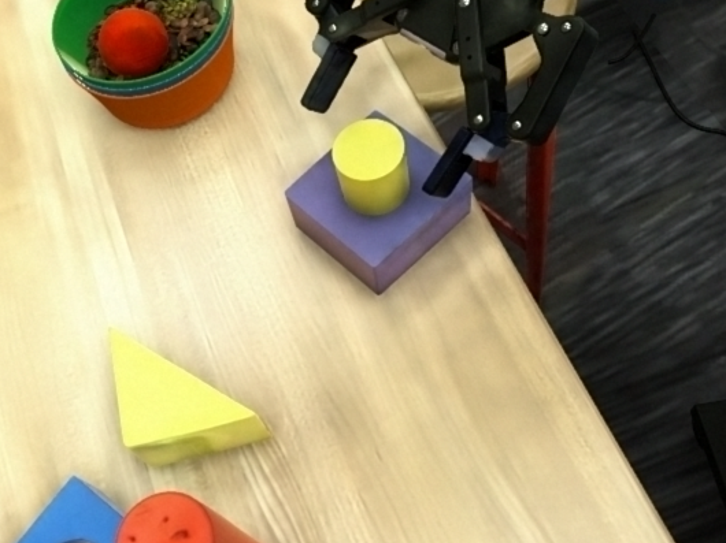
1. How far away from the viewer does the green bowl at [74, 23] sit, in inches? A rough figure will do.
21
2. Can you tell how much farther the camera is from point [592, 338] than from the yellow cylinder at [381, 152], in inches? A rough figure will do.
42
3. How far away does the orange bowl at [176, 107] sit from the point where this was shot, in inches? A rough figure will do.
21
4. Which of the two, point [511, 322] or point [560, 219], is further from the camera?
point [560, 219]
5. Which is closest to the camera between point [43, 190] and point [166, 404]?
point [166, 404]
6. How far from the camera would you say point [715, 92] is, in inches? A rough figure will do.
67
